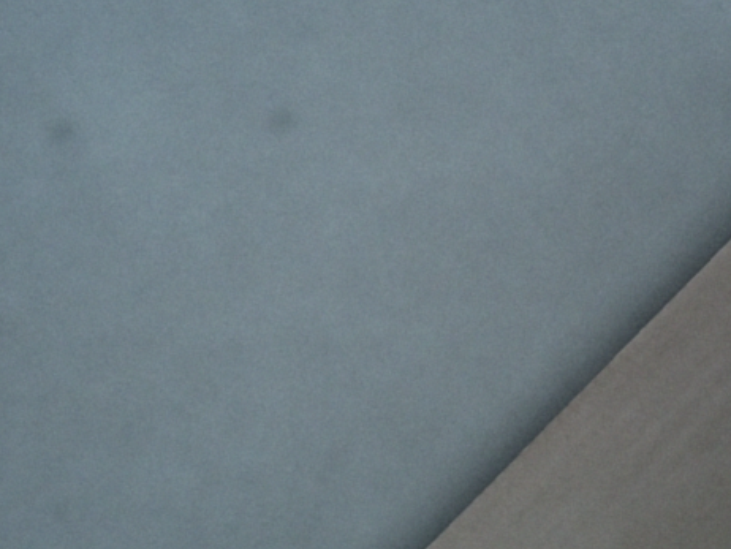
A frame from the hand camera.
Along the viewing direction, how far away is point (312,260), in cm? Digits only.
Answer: 15.3
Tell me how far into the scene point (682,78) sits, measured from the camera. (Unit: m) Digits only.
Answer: 0.150
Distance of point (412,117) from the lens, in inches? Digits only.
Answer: 6.1
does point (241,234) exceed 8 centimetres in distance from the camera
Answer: Yep.
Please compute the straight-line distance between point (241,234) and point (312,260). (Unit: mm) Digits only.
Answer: 9
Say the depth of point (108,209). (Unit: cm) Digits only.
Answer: 15.8
